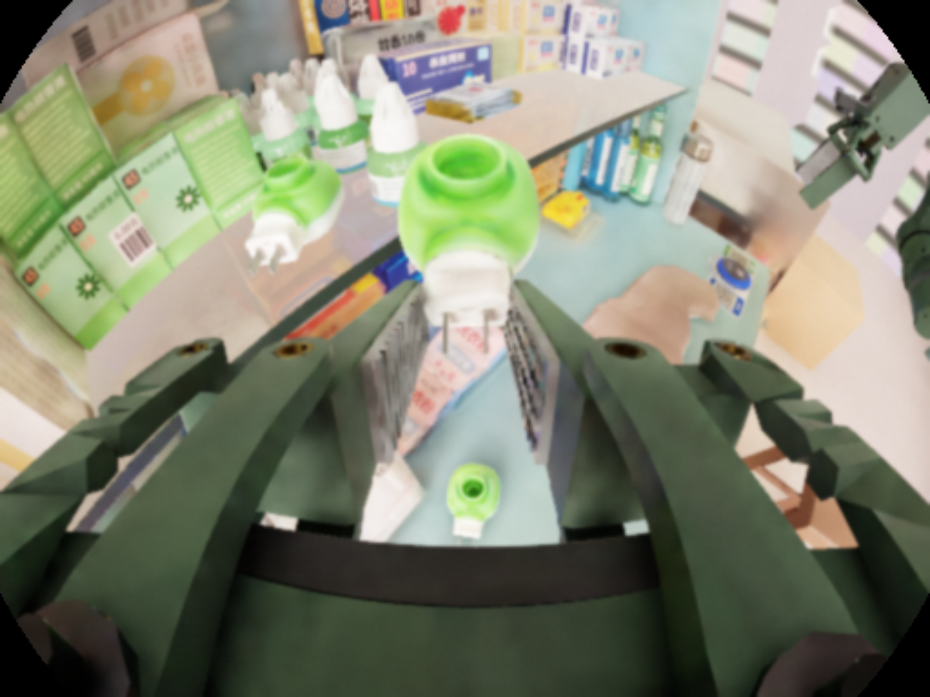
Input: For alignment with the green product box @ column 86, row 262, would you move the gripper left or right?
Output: Left
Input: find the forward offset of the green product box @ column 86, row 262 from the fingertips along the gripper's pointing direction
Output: About 0.021 meters
